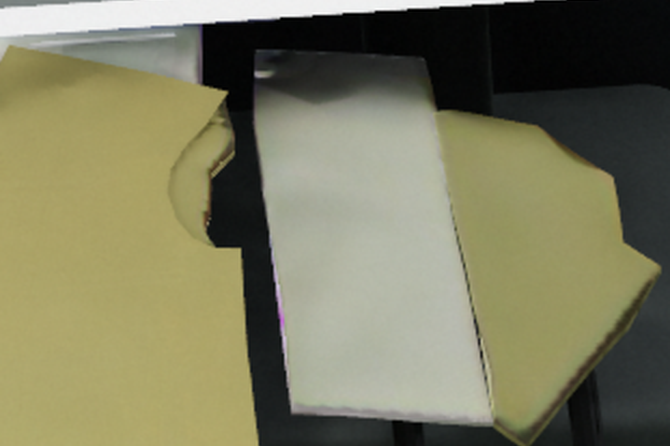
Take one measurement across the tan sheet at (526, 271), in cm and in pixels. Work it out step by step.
True size ≈ 17.0 cm
Edge pixels: (467, 283), (637, 250)
Size in pixels = √((637 - 467)² + (283 - 250)²) = 173 px
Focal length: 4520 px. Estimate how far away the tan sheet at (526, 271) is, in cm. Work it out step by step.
Distance = focal length × true size / size in pixels = 4520 × 17.0 / 173 = 444.2 cm
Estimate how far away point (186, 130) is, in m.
4.162
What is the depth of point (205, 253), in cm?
402.8
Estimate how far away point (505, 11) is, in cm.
516.6
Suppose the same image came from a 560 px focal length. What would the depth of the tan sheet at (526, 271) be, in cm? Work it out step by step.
Distance = focal length × true size / size in pixels = 560 × 17.0 / 173 = 55.0 cm
